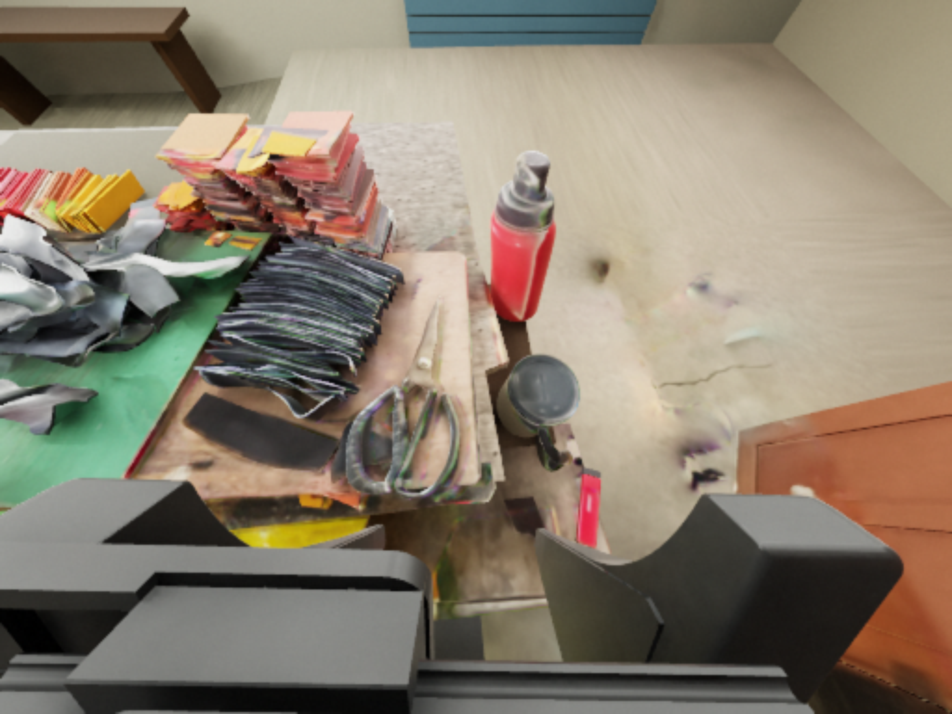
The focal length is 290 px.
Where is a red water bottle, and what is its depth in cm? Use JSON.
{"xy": [528, 259], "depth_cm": 38.5}
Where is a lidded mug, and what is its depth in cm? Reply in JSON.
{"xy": [542, 380], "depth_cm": 37.3}
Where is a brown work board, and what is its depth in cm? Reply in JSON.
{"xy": [211, 480], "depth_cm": 28.4}
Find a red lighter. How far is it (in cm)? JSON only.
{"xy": [590, 475], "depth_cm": 42.6}
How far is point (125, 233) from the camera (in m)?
0.413
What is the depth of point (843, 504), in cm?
67.9
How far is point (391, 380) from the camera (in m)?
0.339
